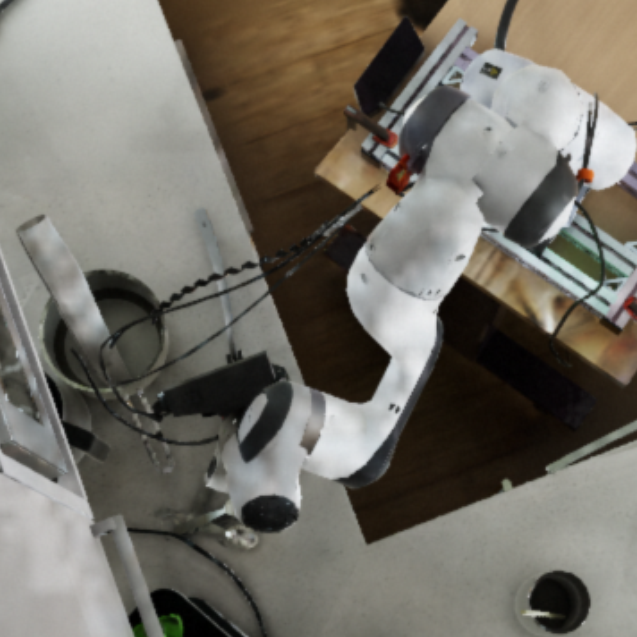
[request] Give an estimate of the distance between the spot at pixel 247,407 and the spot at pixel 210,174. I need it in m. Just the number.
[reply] 0.51
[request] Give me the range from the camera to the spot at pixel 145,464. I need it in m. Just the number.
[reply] 2.08
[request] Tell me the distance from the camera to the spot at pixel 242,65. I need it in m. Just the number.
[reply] 3.18
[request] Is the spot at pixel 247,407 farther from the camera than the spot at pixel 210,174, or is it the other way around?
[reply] spot at pixel 210,174
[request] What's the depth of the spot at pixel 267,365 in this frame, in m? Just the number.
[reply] 1.85
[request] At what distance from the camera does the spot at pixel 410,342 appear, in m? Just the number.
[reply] 1.67
